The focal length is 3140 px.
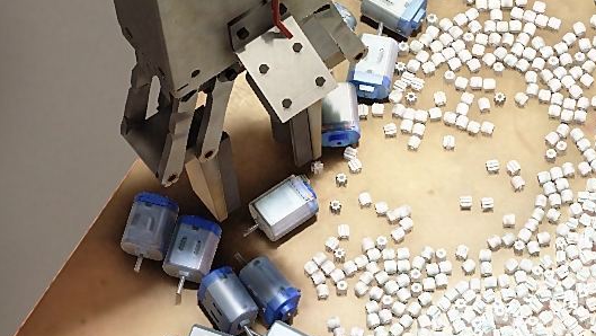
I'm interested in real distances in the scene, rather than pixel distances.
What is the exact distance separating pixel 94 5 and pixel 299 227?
0.904 meters

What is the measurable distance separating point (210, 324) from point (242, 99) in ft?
0.351

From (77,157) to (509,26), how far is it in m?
0.836

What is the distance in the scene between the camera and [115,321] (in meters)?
1.342

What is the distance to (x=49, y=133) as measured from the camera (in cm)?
219.8

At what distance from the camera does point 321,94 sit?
1224mm

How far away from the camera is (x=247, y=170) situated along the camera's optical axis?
1.371 meters

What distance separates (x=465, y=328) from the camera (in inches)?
52.71

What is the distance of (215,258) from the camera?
135.4 cm

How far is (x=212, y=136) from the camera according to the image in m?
1.277

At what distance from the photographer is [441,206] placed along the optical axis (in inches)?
53.65

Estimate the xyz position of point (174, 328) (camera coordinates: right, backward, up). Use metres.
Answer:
(-0.053, -1.340, -0.068)

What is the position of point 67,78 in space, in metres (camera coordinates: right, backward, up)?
(-0.162, -2.216, 0.063)

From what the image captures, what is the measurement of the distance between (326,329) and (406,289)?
0.126 ft
